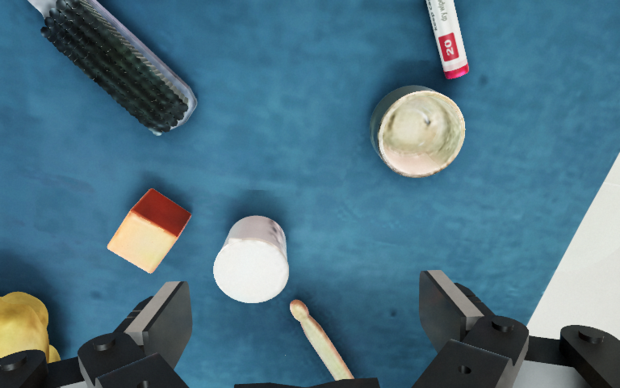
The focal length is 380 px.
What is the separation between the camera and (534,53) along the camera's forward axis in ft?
0.90

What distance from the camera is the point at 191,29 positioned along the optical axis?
26.1cm

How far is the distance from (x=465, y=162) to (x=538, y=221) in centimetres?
9.0

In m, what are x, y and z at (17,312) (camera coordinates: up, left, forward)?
(-0.091, 0.226, 0.296)

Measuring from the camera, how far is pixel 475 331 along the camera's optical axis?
96mm

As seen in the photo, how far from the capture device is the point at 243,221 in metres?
0.31

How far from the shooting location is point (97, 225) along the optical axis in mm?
314

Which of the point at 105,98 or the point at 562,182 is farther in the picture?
the point at 562,182

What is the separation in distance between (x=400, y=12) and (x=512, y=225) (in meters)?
0.20

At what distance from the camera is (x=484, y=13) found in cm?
26.3

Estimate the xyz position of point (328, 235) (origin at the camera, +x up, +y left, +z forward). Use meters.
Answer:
(-0.035, -0.015, 0.325)

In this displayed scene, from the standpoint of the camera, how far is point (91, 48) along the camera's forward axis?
23.9 centimetres

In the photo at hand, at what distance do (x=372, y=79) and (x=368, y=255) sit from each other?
0.483 feet

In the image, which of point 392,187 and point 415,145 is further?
point 392,187

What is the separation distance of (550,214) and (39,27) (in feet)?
1.35

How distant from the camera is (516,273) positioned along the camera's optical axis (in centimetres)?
34.7

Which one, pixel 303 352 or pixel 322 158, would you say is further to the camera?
pixel 303 352
